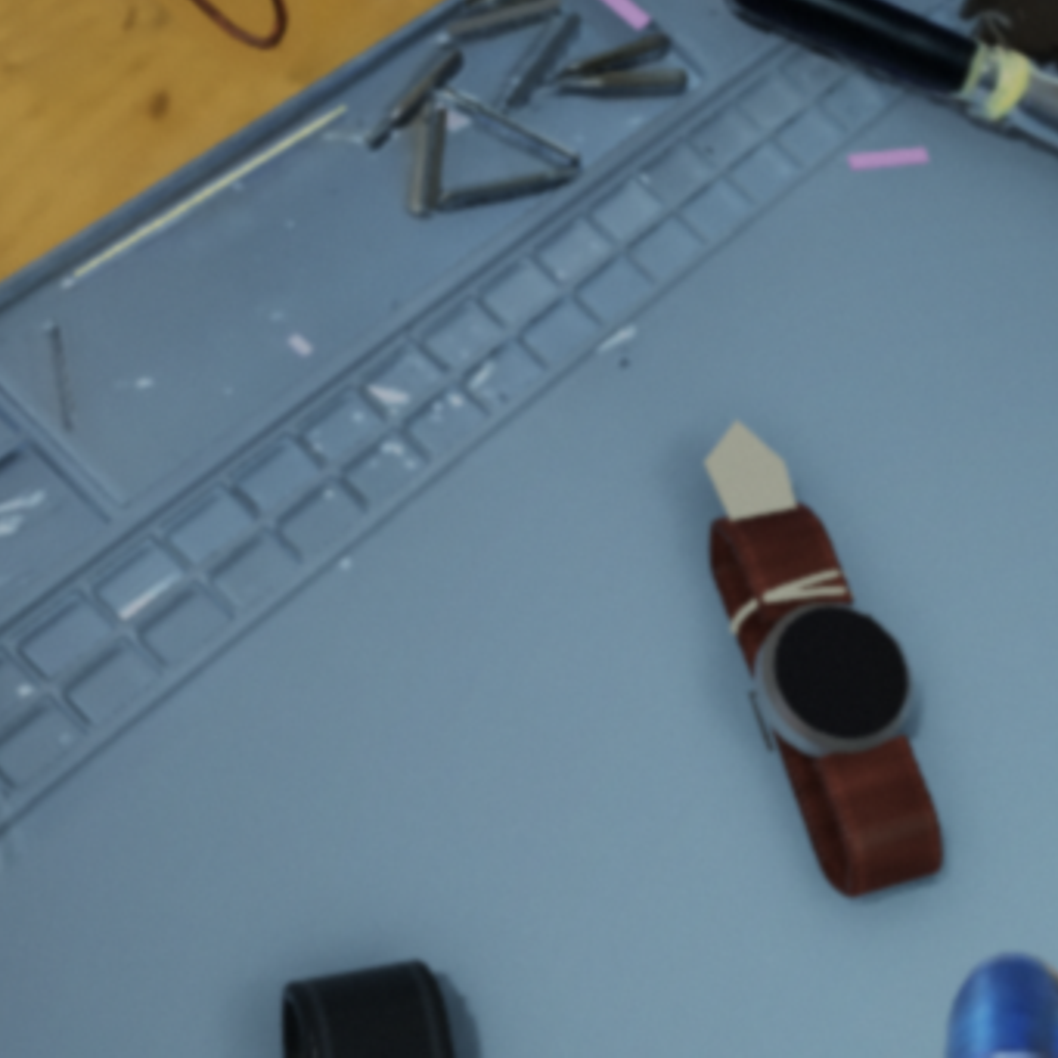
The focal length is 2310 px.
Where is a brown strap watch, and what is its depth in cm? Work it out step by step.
Pixel: (870, 817)
Edges: (745, 428), (897, 883)
Size in pixels = sqrt((897 - 745)^2 + (883 - 428)^2) = 480 px
True size: about 8.6 cm
Depth = focal length * true size / size in pixels = 2310 * 8.6 / 480 = 41.4 cm
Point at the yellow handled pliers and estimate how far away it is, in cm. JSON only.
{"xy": [1013, 23], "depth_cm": 50.1}
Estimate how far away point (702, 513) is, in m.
0.424
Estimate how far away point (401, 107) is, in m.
0.441
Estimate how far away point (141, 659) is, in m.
0.375
